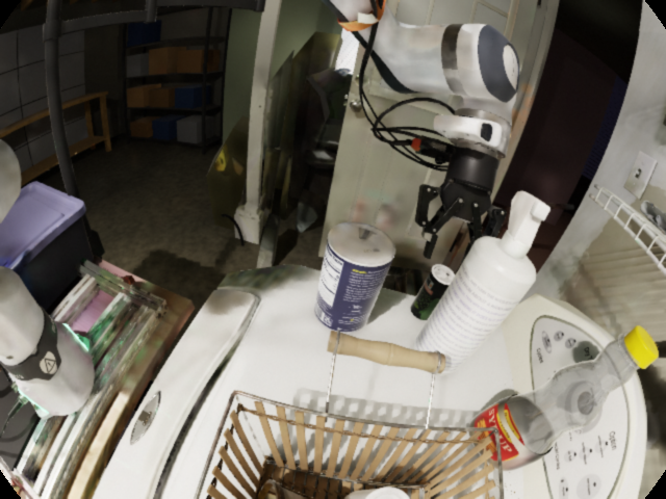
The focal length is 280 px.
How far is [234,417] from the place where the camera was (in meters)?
0.188

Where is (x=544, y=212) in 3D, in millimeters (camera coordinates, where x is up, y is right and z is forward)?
(34, 193, 198)

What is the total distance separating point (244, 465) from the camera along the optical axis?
18.4cm

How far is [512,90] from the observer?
9.39 inches

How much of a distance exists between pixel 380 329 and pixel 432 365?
0.613 feet

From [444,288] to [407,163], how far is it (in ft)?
3.412

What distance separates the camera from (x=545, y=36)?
2.530 feet

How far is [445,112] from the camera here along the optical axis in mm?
1094

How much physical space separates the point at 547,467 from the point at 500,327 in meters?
0.276

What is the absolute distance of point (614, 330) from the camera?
0.377m

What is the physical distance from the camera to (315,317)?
1.316 ft

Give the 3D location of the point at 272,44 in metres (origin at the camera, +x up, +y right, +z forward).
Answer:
(1.101, -0.326, 1.164)

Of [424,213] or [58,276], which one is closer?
[424,213]

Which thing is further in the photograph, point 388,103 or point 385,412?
point 388,103

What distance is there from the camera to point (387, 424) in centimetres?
19.8

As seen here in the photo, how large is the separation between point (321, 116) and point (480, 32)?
6.653 ft

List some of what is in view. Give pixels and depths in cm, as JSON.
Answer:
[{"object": "white appliance", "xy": [180, 370], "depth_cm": 33.3}, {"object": "slatted basket", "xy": [344, 347], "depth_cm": 22.2}, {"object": "blue salt can", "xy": [357, 281], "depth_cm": 31.7}, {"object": "clear bottle", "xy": [519, 441], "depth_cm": 19.7}, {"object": "white bottle", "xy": [466, 326], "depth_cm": 27.6}]

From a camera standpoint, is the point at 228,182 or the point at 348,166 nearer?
the point at 348,166
